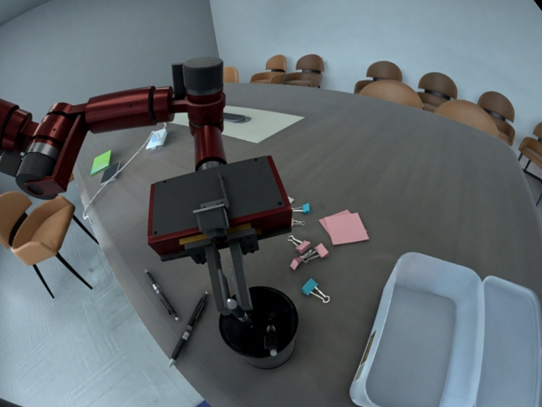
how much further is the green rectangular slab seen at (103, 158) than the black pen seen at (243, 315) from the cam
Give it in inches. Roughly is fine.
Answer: 28
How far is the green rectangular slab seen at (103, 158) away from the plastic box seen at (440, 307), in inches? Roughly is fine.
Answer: 52
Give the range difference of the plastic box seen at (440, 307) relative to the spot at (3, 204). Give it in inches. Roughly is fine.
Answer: -22
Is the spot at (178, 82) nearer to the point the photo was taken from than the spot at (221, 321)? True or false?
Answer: false
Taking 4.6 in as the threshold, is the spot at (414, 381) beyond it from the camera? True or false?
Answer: true
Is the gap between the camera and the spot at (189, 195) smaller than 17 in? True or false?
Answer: true
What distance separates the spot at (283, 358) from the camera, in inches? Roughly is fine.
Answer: 10
